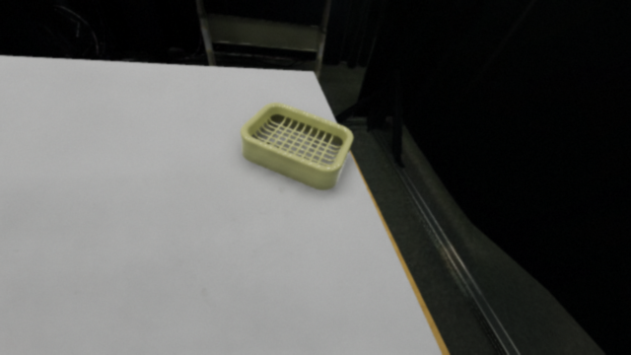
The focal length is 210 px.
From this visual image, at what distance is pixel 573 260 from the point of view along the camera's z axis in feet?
2.623

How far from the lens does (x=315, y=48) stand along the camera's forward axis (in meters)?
1.505

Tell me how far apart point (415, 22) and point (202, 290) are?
125.6 cm

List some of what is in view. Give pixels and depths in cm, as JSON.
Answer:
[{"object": "soap dish", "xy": [293, 169], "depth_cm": 22.9}]

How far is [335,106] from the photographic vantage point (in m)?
1.553

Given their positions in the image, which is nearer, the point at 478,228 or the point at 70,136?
the point at 70,136

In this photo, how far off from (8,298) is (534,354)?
128.2cm

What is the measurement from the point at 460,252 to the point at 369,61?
3.613 feet

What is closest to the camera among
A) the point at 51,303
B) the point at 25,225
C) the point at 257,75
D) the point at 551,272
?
the point at 51,303

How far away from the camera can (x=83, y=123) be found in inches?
9.65

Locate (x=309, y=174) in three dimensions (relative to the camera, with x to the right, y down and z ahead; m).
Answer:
(-0.007, -0.004, 0.226)

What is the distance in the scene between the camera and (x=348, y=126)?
4.529 ft

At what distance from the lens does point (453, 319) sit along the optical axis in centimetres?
77.2

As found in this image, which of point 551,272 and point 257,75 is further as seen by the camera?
point 551,272

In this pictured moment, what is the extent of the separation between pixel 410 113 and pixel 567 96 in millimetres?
797

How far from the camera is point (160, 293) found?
0.510 feet

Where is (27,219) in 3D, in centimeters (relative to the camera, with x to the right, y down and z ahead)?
(-23.9, 3.5, 17.3)

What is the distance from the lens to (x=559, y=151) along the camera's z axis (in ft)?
2.473
